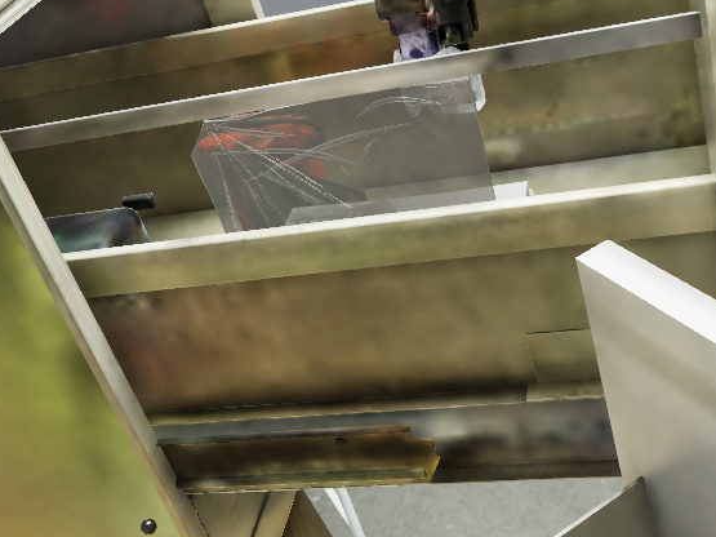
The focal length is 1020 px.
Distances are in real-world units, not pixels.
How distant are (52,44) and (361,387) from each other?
0.50 meters

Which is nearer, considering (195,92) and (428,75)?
(428,75)

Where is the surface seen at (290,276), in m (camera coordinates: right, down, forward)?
(-0.036, 0.004, 0.554)

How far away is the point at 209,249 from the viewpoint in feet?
1.80

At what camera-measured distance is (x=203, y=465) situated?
637mm

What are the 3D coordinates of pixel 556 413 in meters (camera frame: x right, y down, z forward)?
(0.110, 0.080, 0.571)

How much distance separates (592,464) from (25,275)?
1.083 ft

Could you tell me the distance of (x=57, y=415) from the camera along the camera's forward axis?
0.61 metres

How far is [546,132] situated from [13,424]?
0.46 meters

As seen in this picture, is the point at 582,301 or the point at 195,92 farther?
the point at 195,92

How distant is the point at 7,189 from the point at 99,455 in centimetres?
18.9

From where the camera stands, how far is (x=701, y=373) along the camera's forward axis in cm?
33.8

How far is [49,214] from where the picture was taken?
0.99m

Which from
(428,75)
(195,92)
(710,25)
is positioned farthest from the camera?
(195,92)

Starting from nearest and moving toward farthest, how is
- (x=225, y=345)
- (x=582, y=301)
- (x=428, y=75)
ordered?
(x=428, y=75), (x=582, y=301), (x=225, y=345)

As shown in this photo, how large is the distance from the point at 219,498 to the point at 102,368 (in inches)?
6.33

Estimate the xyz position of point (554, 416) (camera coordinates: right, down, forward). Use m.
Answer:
(0.109, 0.082, 0.573)

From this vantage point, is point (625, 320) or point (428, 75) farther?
point (428, 75)

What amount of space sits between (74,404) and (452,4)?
327 millimetres

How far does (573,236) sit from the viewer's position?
49.5 centimetres

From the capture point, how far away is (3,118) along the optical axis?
0.93m

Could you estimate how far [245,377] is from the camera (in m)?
0.61

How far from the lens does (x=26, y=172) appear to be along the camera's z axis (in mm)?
966
